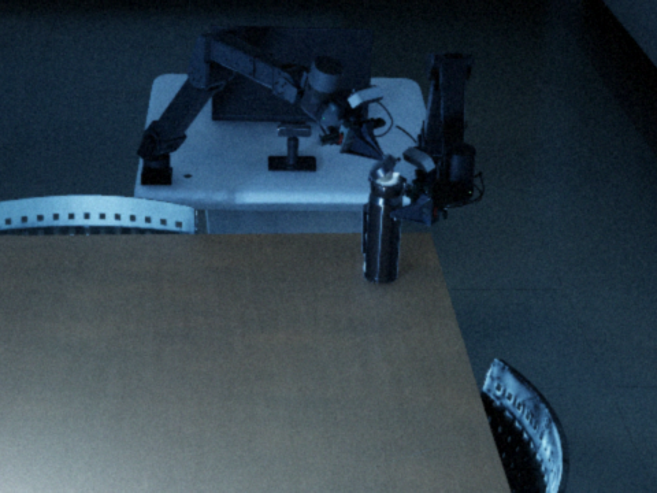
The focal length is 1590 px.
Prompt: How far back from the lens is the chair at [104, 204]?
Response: About 330 cm.

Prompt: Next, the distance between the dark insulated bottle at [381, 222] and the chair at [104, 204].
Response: Estimated: 64 cm.

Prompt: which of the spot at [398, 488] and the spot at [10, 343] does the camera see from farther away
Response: It's the spot at [10, 343].

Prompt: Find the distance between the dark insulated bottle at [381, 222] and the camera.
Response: It's about 301 cm away.

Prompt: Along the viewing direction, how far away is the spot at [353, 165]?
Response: I'd say 365 cm.

